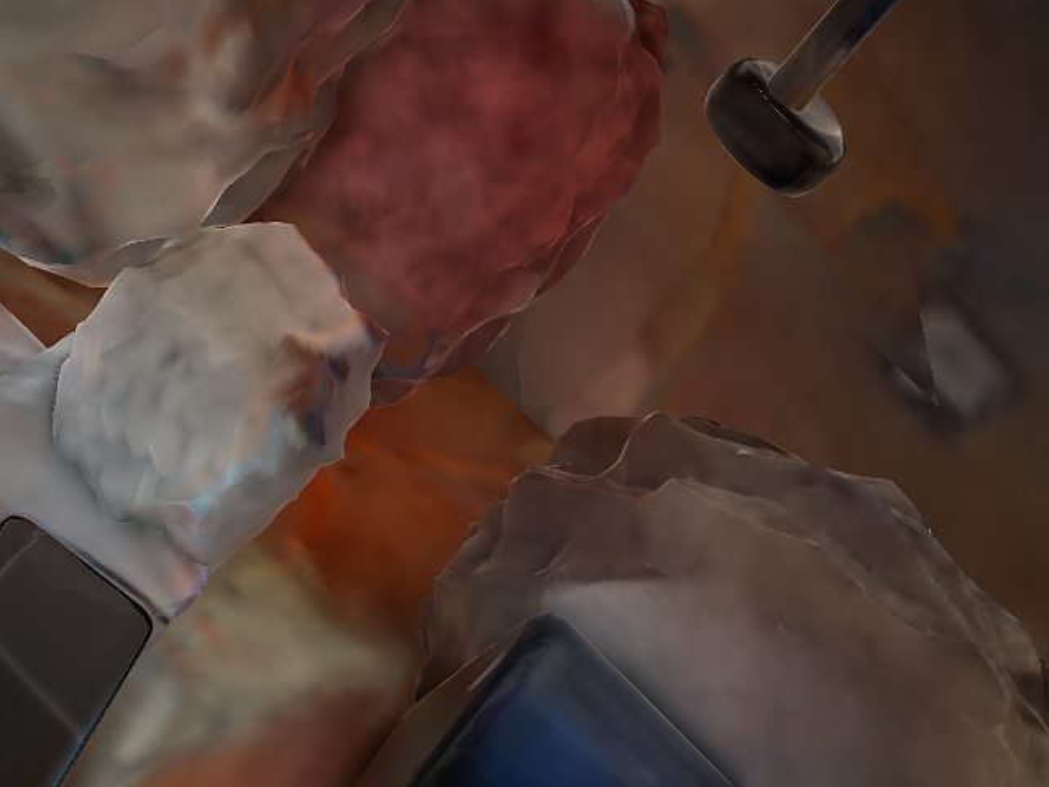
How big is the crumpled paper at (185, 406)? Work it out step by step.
Actual size ≈ 12.0 cm
Endpoints: (93, 490), (336, 271)
Size in the image = √((336 − 93)² + (490 − 271)²) = 327 px
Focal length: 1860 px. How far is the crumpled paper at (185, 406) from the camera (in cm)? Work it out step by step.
Depth = focal length × actual size ÷ size in the image = 1860 × 12.0 ÷ 327 = 68.3 cm
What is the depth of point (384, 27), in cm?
71.1
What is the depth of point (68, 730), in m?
0.582
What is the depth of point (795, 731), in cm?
66.2
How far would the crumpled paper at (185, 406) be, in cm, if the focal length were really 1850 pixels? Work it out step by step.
Depth = focal length × actual size ÷ size in the image = 1850 × 12.0 ÷ 327 = 67.9 cm
